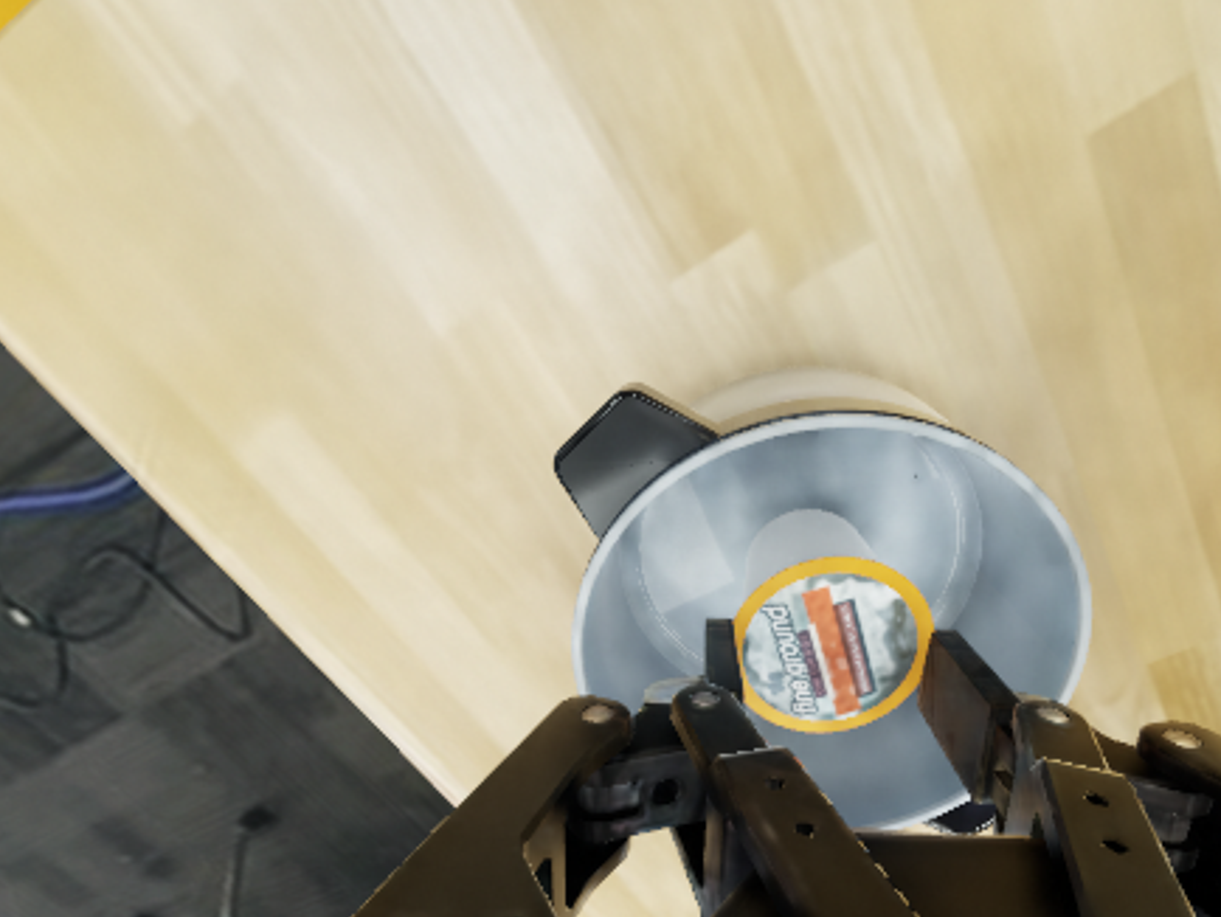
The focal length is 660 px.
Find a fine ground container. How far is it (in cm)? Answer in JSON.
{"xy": [822, 606], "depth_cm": 15.3}
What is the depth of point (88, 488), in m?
1.03
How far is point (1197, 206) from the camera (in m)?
0.17
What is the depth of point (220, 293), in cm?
18.6
